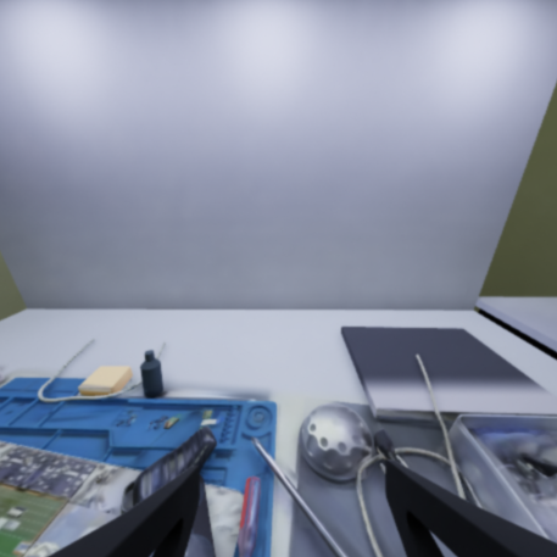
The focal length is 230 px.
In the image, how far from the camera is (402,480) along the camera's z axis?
0.230 feet

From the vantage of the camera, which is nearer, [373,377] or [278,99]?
[373,377]

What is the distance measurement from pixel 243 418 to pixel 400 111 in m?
0.595

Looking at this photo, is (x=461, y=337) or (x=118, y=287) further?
(x=118, y=287)

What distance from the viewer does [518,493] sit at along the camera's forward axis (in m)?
0.196

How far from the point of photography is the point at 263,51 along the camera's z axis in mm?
422

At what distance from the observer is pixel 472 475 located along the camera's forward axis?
0.212m

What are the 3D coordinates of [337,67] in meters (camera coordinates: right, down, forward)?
(0.105, -0.378, 0.428)

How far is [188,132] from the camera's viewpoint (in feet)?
1.524

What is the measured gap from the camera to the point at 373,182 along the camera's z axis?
0.488 metres

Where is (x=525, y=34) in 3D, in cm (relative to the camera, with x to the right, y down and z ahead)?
(42.7, -41.9, 40.8)

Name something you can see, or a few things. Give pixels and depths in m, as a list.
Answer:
- dark bottle (151, 383): 0.322 m
- dark grey rectangular slab (456, 368): 0.358 m
- red handled screwdriver (251, 512): 0.188 m

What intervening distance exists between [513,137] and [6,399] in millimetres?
982

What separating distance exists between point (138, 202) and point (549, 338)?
0.868 meters

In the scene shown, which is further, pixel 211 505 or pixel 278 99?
pixel 278 99

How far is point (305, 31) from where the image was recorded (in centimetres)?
41.2

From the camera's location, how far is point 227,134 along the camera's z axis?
465 millimetres

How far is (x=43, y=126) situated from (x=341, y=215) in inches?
24.52
